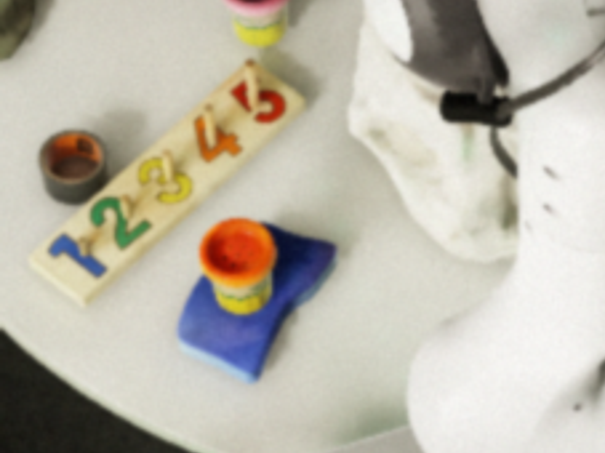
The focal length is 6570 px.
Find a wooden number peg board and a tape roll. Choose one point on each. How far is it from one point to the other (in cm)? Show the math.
Wooden number peg board: at (190, 179), depth ≈ 447.5 cm
Tape roll: at (97, 182), depth ≈ 446.8 cm
Gap in the image plane ≈ 6.3 cm
Depth gap = 447.5 - 446.8 = 0.7 cm
Straight-line distance = sqrt(gap in the image plane^2 + depth gap^2) = sqrt(6.3^2 + 0.7^2) = 6.3 cm
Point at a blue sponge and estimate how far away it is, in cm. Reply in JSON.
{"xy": [307, 257], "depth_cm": 443.7}
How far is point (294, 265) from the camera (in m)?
4.433
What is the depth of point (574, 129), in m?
3.788
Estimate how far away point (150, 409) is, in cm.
438.7
